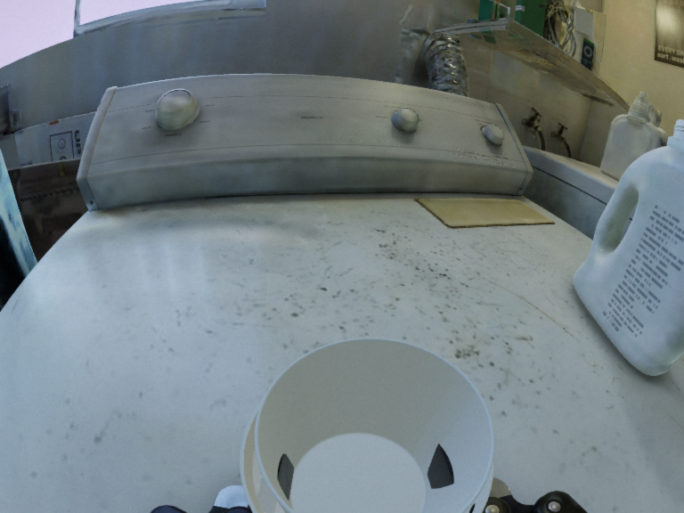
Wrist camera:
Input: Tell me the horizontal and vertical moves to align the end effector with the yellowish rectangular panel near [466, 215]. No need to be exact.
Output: 16 cm to the right, 8 cm up
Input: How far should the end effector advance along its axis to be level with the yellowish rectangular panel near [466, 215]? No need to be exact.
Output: roughly 29 cm
